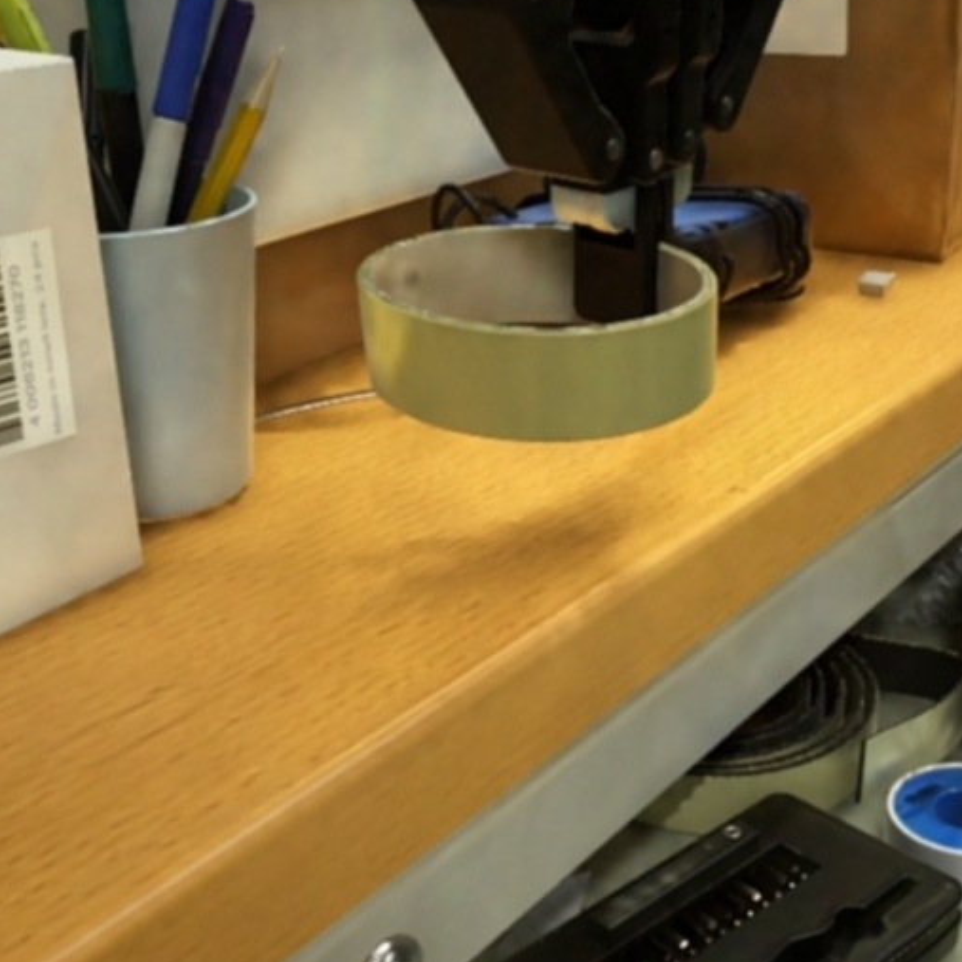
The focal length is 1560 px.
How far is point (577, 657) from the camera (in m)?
0.369
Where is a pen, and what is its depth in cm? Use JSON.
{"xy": [162, 156], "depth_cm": 40.0}
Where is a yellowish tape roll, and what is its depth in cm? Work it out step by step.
Position in the image: (475, 367)
Edge pixels: (362, 333), (716, 333)
Apparent size = 716 - 362 = 354 px
Real size: about 7.8 cm
Depth = focal length * real size / apparent size = 1560 * 7.8 / 354 = 34.4 cm
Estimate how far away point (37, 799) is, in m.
0.296
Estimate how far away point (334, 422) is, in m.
0.484
